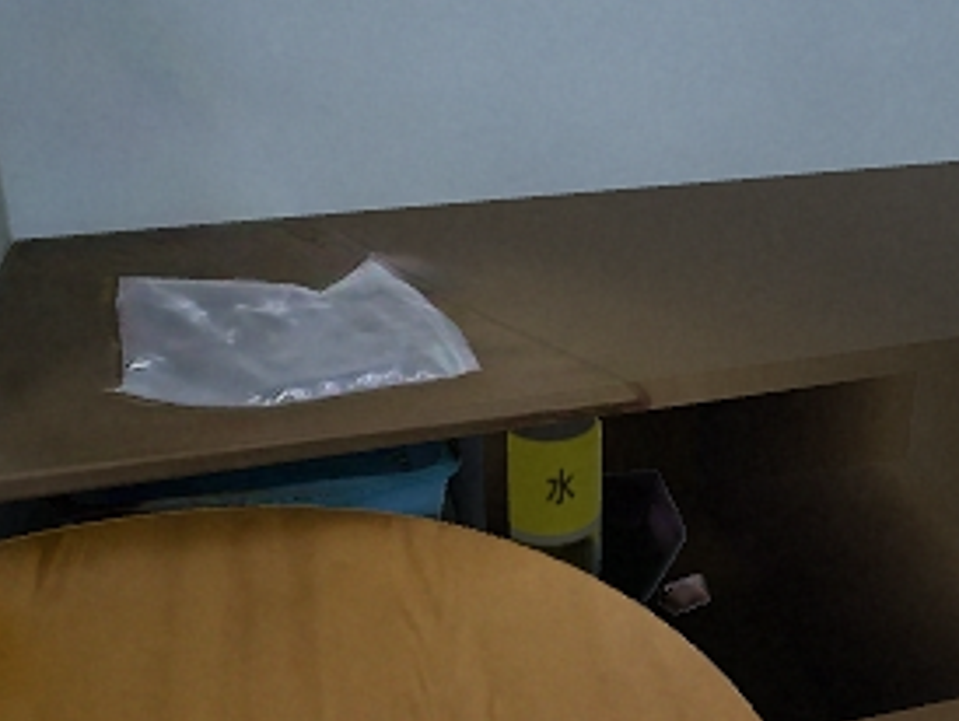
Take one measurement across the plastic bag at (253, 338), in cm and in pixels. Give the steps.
Actual span ≈ 21.5 cm
Opposite edges: (123, 348), (454, 324)
Span in pixels = √((454 - 123)² + (348 - 324)²) = 332 px
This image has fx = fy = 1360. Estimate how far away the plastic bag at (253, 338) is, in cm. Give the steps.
Depth = focal length × actual span / span in pixels = 1360 × 21.5 / 332 = 88.1 cm
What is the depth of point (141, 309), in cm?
92.4
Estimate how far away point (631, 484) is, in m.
1.117
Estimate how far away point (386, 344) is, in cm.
87.6
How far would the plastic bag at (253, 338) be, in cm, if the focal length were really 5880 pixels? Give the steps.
Depth = focal length × actual span / span in pixels = 5880 × 21.5 / 332 = 380.8 cm
